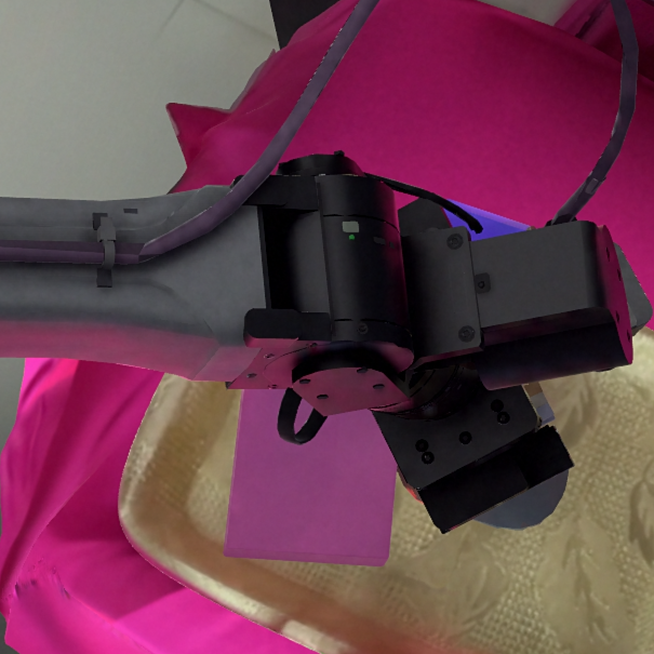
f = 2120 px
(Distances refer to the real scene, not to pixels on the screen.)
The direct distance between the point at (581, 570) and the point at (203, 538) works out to 19.5 cm.
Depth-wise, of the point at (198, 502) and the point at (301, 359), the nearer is the point at (301, 359).
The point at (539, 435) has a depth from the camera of 95.2 cm.
